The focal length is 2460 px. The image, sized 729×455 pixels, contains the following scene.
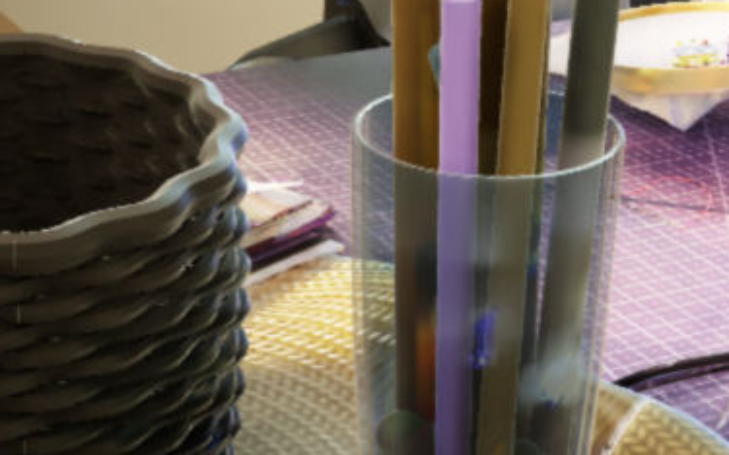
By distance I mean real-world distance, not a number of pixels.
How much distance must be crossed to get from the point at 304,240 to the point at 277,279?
3.1 cm

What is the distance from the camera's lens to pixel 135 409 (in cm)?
58.9

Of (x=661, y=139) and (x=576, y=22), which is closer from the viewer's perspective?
(x=576, y=22)

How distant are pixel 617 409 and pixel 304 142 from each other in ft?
0.896

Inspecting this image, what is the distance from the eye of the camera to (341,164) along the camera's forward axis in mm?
907

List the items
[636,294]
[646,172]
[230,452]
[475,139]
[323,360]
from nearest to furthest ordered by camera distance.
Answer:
1. [475,139]
2. [230,452]
3. [323,360]
4. [636,294]
5. [646,172]

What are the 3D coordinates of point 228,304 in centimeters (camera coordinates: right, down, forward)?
(-3.4, 1.9, 61.6)

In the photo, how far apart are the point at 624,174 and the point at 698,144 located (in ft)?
0.146

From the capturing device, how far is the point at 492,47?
578 mm

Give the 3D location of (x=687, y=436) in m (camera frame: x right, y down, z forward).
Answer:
(0.087, 0.057, 0.665)

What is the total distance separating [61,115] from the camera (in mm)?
692

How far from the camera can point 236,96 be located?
97.3 cm

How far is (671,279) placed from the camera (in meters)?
0.816

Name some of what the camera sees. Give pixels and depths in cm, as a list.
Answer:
- pens (444, 63): 56.1 cm

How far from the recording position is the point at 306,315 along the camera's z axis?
77.5 centimetres

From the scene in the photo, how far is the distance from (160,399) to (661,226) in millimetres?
309

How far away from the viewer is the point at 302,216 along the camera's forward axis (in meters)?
0.832

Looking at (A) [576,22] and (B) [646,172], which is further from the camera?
(B) [646,172]
